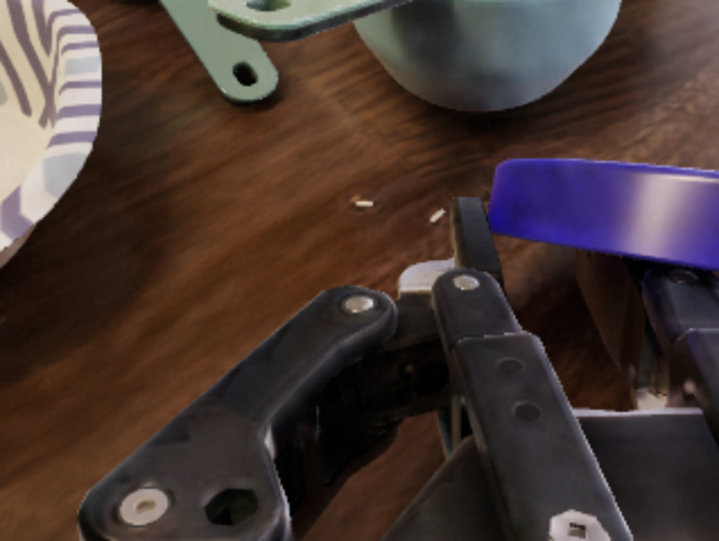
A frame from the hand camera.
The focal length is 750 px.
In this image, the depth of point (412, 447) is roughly 6.9 in.
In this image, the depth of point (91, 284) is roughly 8.3 in.
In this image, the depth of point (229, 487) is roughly 3.5 in.
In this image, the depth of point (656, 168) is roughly 4.7 in.
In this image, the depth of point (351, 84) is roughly 10.3 in.
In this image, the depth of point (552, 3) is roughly 7.6 in.
